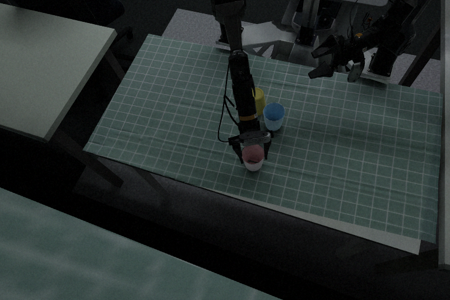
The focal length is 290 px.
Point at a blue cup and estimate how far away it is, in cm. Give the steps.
Position in the image: (271, 110)
Edges: (274, 102), (274, 130)
Span in the image = 130 − 102 = 28 px
Real span ≈ 9.6 cm
Depth = focal length × real span / span in the image = 290 × 9.6 / 28 = 99.4 cm
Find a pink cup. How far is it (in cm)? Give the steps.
Position in the image: (255, 151)
Edges: (243, 160), (264, 156)
Span in the image = √((264 − 243)² + (160 − 156)²) = 21 px
Real span ≈ 7.6 cm
Depth = focal length × real span / span in the image = 290 × 7.6 / 21 = 105.0 cm
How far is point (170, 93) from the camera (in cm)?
116.6
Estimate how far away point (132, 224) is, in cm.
175.6
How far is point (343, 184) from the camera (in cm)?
96.3
